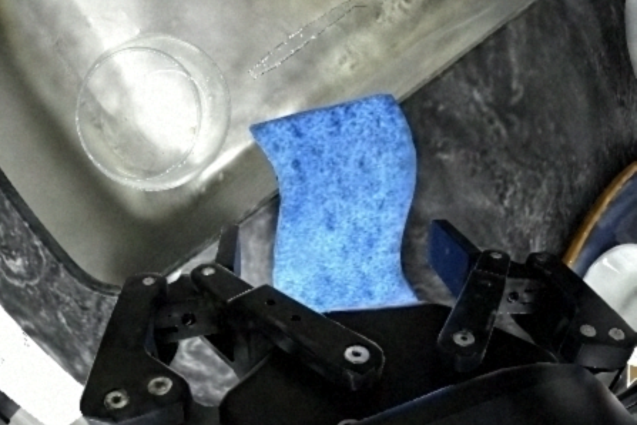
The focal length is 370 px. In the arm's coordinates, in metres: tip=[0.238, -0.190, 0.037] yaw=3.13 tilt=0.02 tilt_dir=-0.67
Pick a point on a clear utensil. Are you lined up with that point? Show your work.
Clear utensil: at (272, 54)
Where the gripper would land: (332, 228)
Error right in the picture ≈ -0.027 m
Error up in the picture ≈ 0.091 m
Picture right, in the arm's axes = (cos(yaw), sin(yaw)) = (cos(3.13), sin(3.13)) = (-1.000, 0.012)
Picture up, in the arm's axes = (-sin(yaw), cos(yaw)) = (-0.012, -1.000)
Move = error right × picture right + error up × picture up = -0.027 × (-1.000, 0.012) + 0.091 × (-0.012, -1.000) = (0.026, -0.091) m
Target = tip + move = (0.238, -0.190) + (0.026, -0.091) = (0.264, -0.281) m
Distance to move = √(0.026² + (-0.091)²) = 0.095 m
Lined up (within 0.02 m)? 0.095 ≥ 0.02, so no
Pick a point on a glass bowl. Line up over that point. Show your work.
Glass bowl: at (175, 130)
Where the gripper would land: (332, 228)
Error right in the picture ≈ -0.115 m
Error up in the picture ≈ 0.026 m
Picture right, in the arm's axes = (cos(yaw), sin(yaw)) = (cos(3.13), sin(3.13)) = (-1.000, 0.012)
Picture up, in the arm's axes = (-sin(yaw), cos(yaw)) = (-0.012, -1.000)
Move = error right × picture right + error up × picture up = -0.115 × (-1.000, 0.012) + 0.026 × (-0.012, -1.000) = (0.115, -0.027) m
Target = tip + move = (0.238, -0.190) + (0.115, -0.027) = (0.353, -0.217) m
Distance to move = √(0.115² + (-0.027)²) = 0.118 m
Lined up to begin with (within 0.02 m)? 0.118 ≥ 0.02, so no
